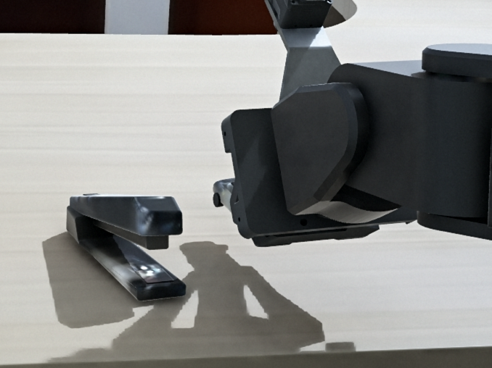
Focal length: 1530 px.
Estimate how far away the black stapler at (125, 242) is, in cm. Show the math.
Physical span ≈ 5.2 cm
Opposite edges: (123, 194), (128, 290)
Apparent span = √((128 − 123)² + (290 − 194)²) = 96 px
Depth = focal length × physical span / apparent span = 1530 × 5.2 / 96 = 82.9 cm
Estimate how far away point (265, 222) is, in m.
0.77
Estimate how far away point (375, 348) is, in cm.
79.2
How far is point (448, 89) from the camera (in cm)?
63.7
